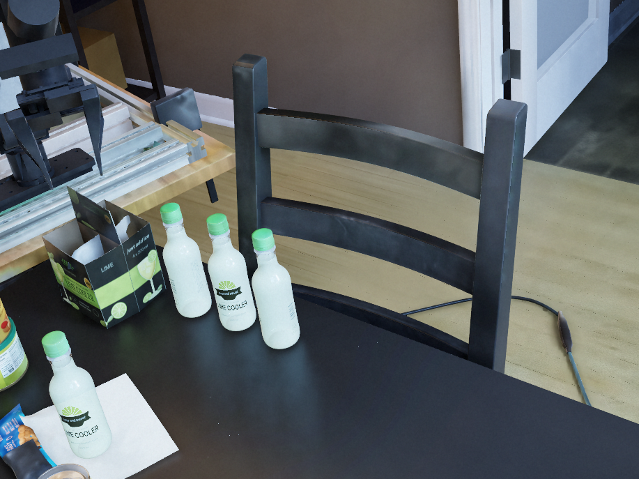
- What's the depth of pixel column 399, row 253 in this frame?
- ~121.0 cm
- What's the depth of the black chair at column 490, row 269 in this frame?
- ~111.0 cm
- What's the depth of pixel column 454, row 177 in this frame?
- ~111.1 cm
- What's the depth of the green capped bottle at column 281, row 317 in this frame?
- ~116.5 cm
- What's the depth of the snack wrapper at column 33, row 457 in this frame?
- ~107.8 cm
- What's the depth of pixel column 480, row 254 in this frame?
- ~111.1 cm
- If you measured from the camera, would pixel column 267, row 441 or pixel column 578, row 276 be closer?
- pixel column 267, row 441
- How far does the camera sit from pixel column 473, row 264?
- ~113.2 cm
